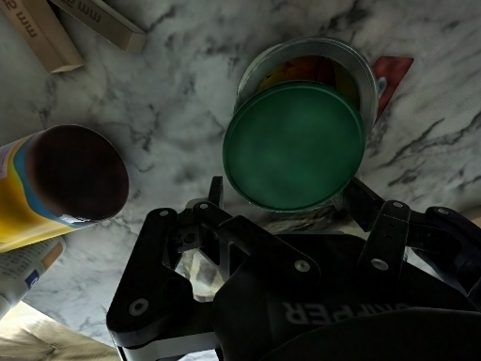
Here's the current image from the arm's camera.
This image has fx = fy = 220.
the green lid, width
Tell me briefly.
It measures about 0.087 m.
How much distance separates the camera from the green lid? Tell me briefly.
The green lid sits about 0.134 m away.
